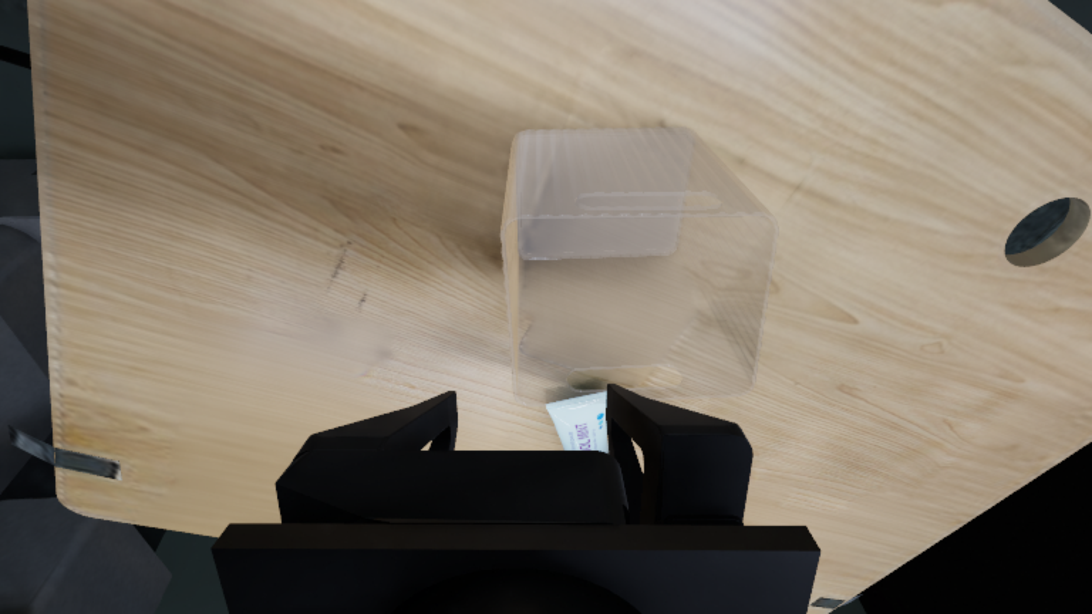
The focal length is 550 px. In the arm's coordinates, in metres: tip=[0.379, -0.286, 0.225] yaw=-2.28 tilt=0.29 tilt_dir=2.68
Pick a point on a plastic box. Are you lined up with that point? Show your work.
Plastic box: at (680, 249)
Going straight down, the gripper lands at: (518, 217)
Offset right in the picture ≈ 0.095 m
Offset up in the picture ≈ -0.022 m
Picture right, in the arm's axes = (cos(yaw), sin(yaw)) = (cos(-2.28), sin(-2.28)) = (-0.651, -0.759)
Picture up, in the arm's axes = (-sin(yaw), cos(yaw)) = (0.759, -0.651)
Move = offset right * picture right + offset up * picture up = 0.095 * (-0.651, -0.759) + (-0.022) * (0.759, -0.651) = (-0.079, -0.058) m
Goal = tip + move = (0.379, -0.286) + (-0.079, -0.058) = (0.300, -0.344) m
Length of the move = sqrt((-0.079)^2 + (-0.058)^2) = 0.098 m
Lined up (within 0.02 m)? 0.098 >= 0.02, so no
